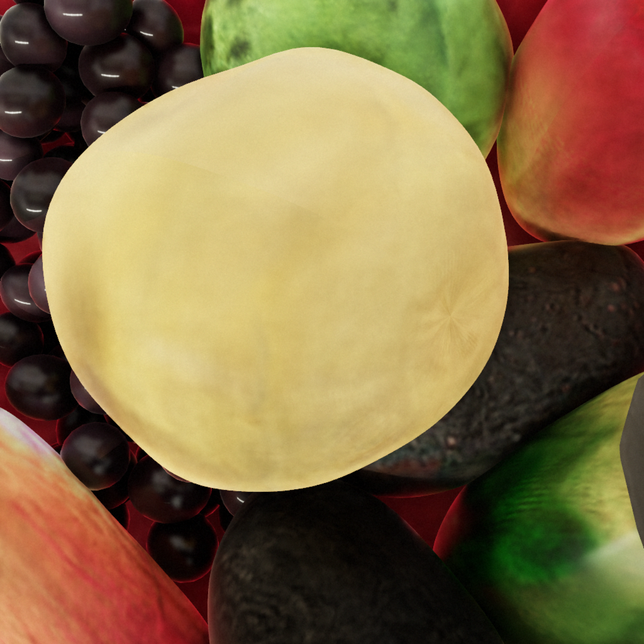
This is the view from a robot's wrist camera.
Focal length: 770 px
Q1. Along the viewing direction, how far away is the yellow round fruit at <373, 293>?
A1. 4.1 inches

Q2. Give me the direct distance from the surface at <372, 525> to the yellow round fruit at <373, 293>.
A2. 2.9 inches

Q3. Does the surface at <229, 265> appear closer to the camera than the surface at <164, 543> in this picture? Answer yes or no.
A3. Yes

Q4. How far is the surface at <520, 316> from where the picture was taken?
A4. 6.3 inches

